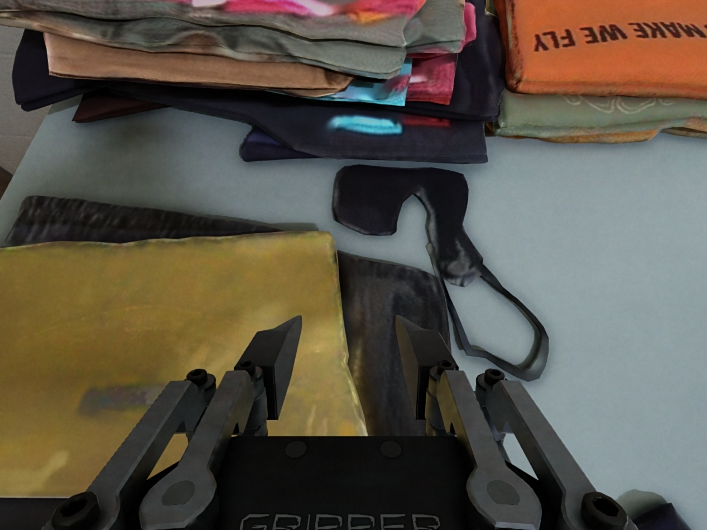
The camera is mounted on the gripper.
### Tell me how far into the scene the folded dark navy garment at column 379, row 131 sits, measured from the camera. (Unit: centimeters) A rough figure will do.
The camera is 25cm from the folded dark navy garment at column 379, row 131.

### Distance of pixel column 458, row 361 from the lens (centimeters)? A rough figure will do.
Close to 22cm.

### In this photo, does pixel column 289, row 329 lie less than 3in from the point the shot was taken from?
No.

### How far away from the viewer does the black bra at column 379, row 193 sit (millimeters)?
259mm from the camera.

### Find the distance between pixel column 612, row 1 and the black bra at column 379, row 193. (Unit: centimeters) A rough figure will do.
About 24cm.

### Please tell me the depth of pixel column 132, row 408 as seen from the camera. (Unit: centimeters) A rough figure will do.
The depth is 18cm.

